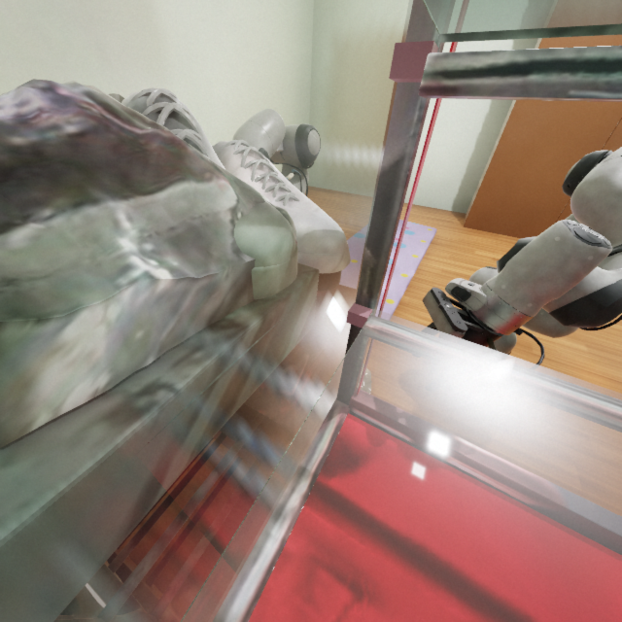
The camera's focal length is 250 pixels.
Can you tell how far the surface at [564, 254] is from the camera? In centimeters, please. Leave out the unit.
34.4
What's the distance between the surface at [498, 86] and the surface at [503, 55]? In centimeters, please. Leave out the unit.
1.5
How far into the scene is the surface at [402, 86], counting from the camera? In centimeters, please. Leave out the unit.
23.2
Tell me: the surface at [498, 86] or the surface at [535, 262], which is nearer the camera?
surface at [498, 86]
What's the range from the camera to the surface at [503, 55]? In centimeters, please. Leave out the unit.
16.9
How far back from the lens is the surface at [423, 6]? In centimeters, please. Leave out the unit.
20.1
